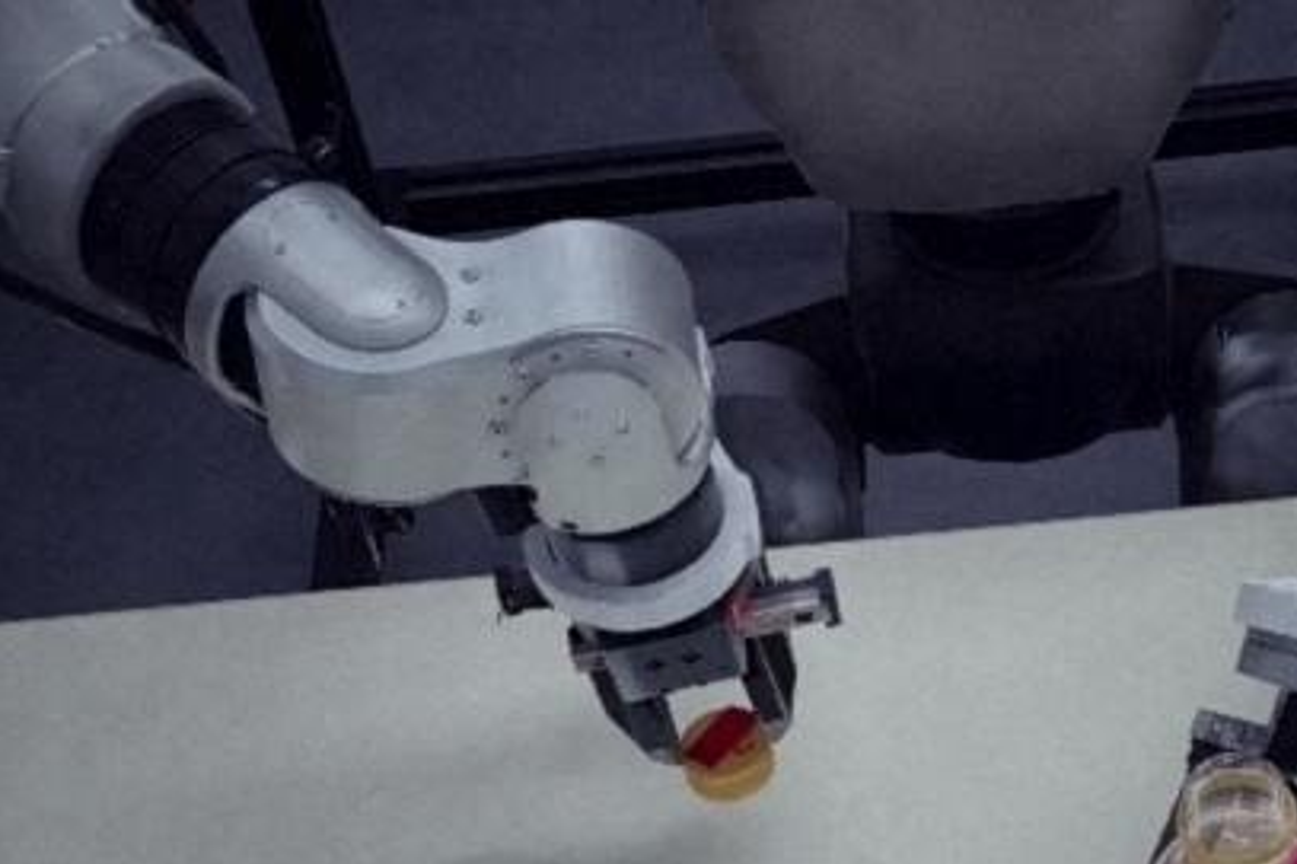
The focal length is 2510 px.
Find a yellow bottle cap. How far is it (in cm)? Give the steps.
Pixel: (734, 754)
Endpoints: (712, 711), (741, 799)
Apparent size = √((741 − 712)² + (799 − 711)²) = 93 px
Real size ≈ 3.0 cm
Distance = focal length × real size / apparent size = 2510 × 3.0 / 93 = 81.0 cm
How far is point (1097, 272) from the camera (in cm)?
101.1
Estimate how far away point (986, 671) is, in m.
0.869
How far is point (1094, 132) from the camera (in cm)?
91.1
